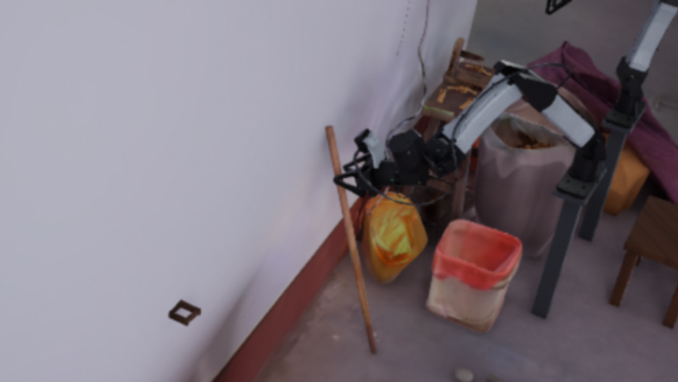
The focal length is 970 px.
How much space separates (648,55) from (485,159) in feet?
1.70

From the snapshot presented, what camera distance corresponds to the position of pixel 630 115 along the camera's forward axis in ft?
8.88

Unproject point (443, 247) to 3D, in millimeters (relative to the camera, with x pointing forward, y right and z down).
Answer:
(2504, 271, 145)

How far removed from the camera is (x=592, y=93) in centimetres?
323.2

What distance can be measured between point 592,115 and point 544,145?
479mm

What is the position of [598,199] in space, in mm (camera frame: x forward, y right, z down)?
(2867, 768, 24)

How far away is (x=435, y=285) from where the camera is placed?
8.177ft

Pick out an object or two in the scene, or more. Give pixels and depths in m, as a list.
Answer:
- square bin (468, 269): 2.416 m
- wooden stick (361, 281): 2.285 m

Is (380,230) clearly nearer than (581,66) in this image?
Yes

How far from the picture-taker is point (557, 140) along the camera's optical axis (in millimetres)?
2840

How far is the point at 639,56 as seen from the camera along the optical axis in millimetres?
2619

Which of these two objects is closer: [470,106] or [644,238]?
[470,106]

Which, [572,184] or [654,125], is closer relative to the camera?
[572,184]

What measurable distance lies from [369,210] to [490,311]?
1.372 ft

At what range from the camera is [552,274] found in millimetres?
2510

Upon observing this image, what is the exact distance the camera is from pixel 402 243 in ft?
8.50

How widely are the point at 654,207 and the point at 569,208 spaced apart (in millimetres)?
457

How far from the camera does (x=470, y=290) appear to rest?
244.8 centimetres
